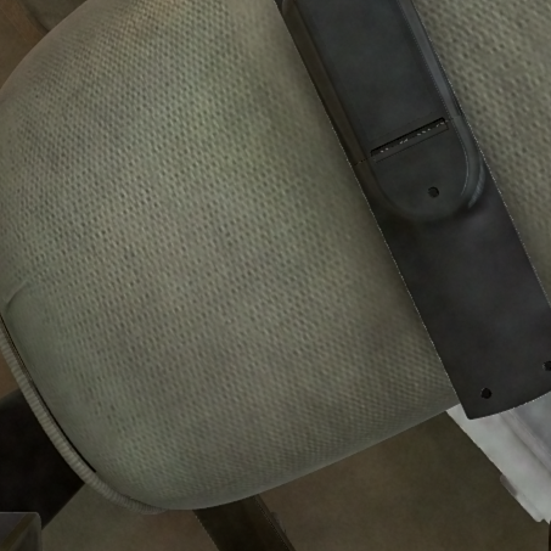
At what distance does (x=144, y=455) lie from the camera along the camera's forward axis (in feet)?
1.25

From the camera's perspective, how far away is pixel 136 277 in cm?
35.6

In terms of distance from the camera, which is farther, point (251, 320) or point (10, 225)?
point (10, 225)

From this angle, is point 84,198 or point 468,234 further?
point 84,198

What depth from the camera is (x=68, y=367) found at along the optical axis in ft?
1.22

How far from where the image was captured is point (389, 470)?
109.3 centimetres

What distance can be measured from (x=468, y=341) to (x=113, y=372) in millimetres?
153

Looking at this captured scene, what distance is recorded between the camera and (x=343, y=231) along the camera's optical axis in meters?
0.34

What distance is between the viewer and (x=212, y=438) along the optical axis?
374 mm

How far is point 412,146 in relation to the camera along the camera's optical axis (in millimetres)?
311

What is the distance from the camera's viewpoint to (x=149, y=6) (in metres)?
0.39

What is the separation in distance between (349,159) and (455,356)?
0.293 feet

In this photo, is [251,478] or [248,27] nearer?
[248,27]

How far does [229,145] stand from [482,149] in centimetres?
10.5

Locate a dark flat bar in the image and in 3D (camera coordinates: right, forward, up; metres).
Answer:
(439, 259), at (0.065, 0.324, 0.006)

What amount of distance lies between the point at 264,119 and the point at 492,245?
0.11 meters

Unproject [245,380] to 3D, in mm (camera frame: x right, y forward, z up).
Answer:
(-13, 361, -45)

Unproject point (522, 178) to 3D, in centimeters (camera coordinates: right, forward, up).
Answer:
(10.1, 33.3, 4.0)
